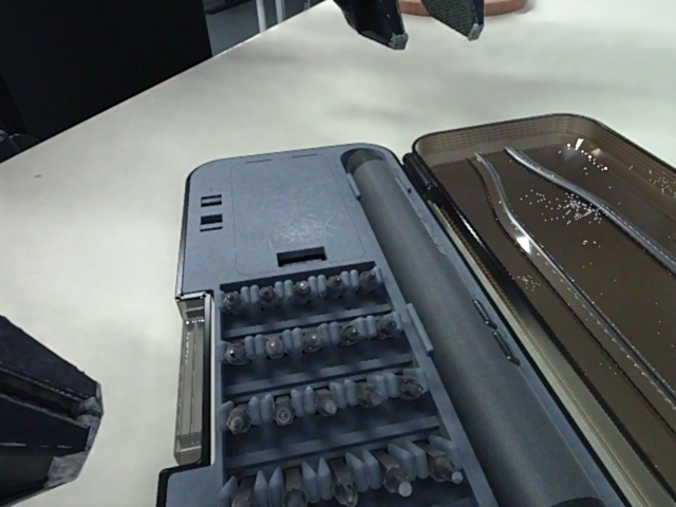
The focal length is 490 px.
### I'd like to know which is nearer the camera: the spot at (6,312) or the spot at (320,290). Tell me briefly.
Going with the spot at (320,290).

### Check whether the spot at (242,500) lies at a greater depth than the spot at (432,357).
no

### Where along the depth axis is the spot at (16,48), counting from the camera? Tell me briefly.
110.2cm from the camera.

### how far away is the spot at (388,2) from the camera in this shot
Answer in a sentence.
I'd estimate 15.8cm.

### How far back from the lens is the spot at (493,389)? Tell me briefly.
Looks like 9.3cm.

